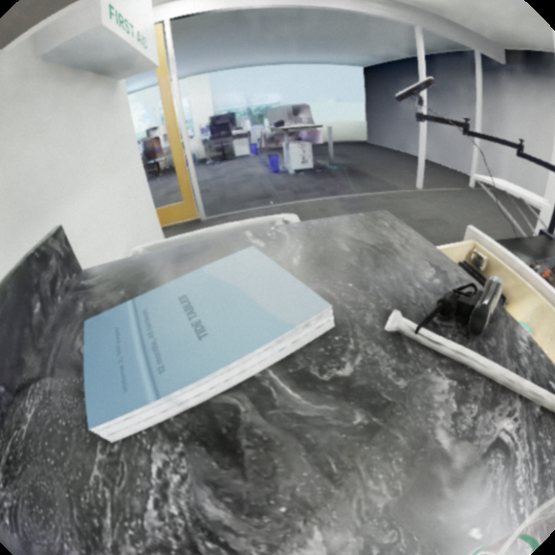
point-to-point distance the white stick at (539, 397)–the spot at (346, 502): 185 millimetres
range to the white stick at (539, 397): 124 millimetres
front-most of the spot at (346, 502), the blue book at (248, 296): the spot at (346, 502)
